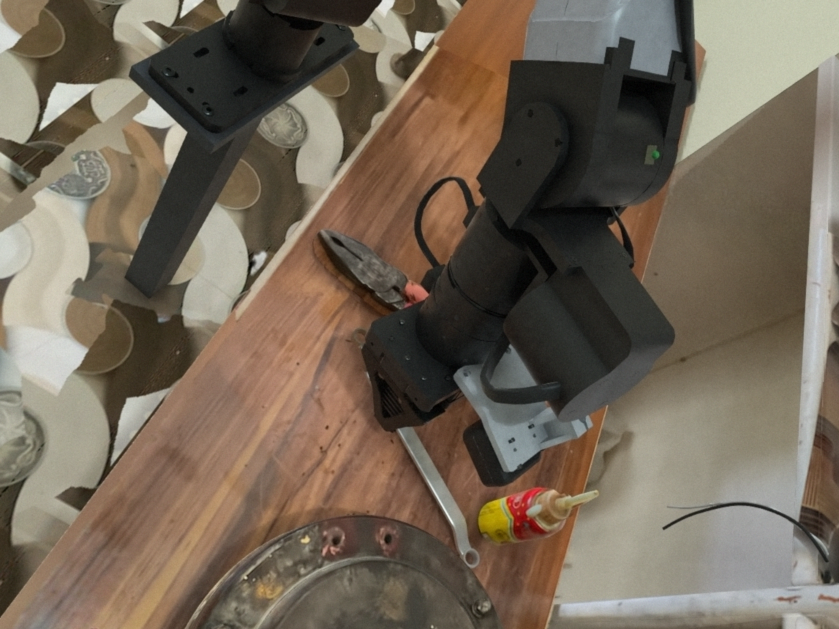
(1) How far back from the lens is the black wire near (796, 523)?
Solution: 40.5 cm.
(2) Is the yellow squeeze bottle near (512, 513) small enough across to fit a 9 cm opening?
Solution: Yes.
